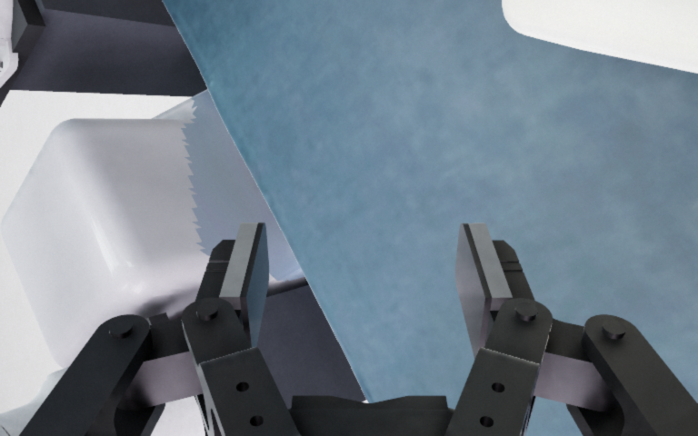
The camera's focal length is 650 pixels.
<question>Determine if the end effector, advanced 10 inches along its pointing direction, would still be short of the surface at (441, 274). True or false?</question>
<answer>false</answer>
<question>Determine if the end effector, advanced 10 inches along its pointing direction, would still be short of the surface at (563, 317). True or false?</question>
<answer>false</answer>
<question>Determine if the end effector, advanced 10 inches along its pointing direction, would still be short of the surface at (416, 244). True or false?</question>
<answer>false</answer>
<question>How far must I translate sideways so my jaws align with the surface at (416, 244)? Give it in inches.</question>
<answer>1.6 inches right</answer>
